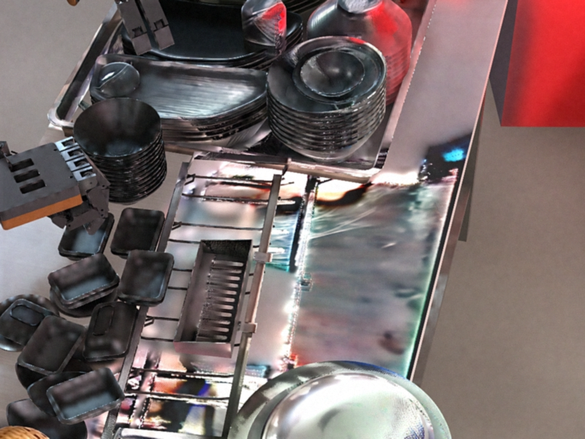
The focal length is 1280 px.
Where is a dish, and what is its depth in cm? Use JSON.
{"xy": [127, 237], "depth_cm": 199.1}
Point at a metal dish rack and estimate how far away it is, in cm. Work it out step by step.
Position in the image: (240, 360)
Edges: (120, 371), (239, 401)
Size in pixels = √((239 − 120)² + (401 − 371)²) = 123 px
Physical size ≈ 17.7 cm
Distance = focal length × physical size / size in pixels = 1280 × 17.7 / 123 = 184.2 cm
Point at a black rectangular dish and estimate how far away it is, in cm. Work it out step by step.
Position in the image: (93, 390)
Edges: (53, 409), (118, 383)
Size in pixels = √((118 − 53)² + (409 − 383)²) = 70 px
Physical size ≈ 9.2 cm
Distance = focal length × physical size / size in pixels = 1280 × 9.2 / 70 = 168.2 cm
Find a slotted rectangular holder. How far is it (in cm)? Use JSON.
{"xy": [215, 270], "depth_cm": 194.3}
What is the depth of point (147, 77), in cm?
215.1
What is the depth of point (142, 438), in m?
1.68
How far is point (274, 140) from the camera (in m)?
2.16
